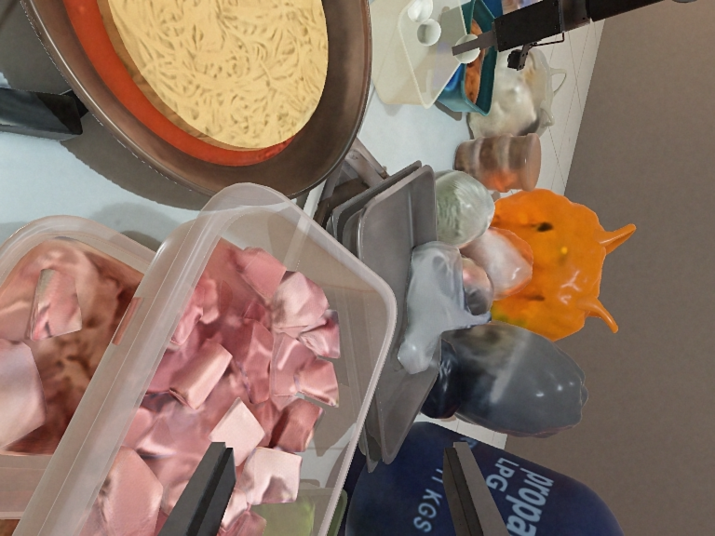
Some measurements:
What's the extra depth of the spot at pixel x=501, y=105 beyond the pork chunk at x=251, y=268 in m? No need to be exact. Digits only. 0.54
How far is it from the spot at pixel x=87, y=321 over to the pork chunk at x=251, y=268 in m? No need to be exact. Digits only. 0.13
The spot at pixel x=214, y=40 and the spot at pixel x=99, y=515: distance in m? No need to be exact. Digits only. 0.40
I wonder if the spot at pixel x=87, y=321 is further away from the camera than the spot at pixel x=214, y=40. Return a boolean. False
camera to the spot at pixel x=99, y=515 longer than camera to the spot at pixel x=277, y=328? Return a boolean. False
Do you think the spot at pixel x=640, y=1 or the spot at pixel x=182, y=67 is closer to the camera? spot at pixel x=182, y=67
